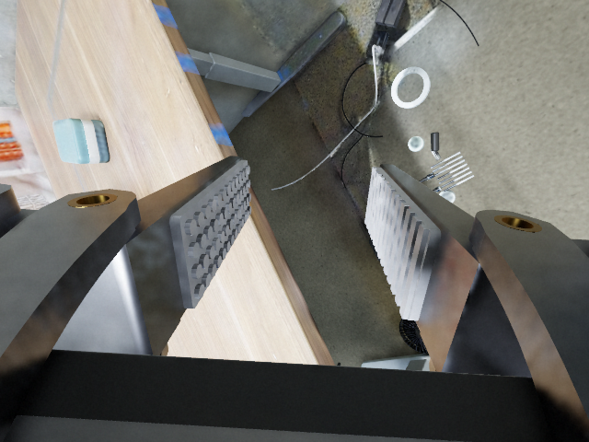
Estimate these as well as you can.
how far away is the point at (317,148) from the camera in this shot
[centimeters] 125.7
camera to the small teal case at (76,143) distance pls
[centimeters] 48.5
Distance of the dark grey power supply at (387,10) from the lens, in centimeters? 92.4
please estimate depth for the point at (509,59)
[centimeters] 77.3
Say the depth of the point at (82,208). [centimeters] 4.0
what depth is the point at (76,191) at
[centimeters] 70.2
